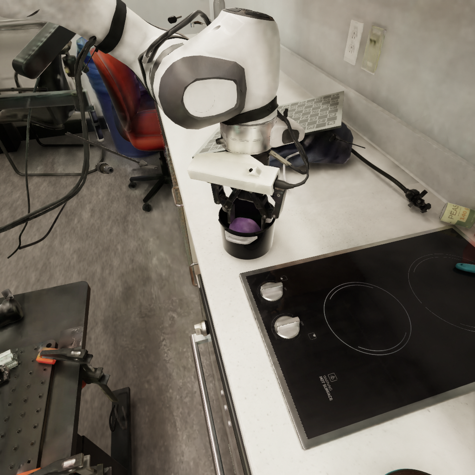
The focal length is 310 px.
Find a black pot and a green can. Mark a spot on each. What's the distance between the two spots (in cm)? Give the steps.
Black pot: at (231, 240), depth ~ 57.5 cm
Green can: at (465, 216), depth ~ 67.0 cm
Gap in the image plane ~ 50.2 cm
Depth gap = 67.0 - 57.5 = 9.5 cm
Total distance = sqrt(gap in the image plane**2 + depth gap**2) = sqrt(50.2**2 + 9.5**2) = 51.1 cm
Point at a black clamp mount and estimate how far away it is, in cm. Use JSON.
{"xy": [418, 200], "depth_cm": 70.1}
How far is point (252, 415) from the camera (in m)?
0.430
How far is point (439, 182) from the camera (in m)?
0.771
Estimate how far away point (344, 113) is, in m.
1.093
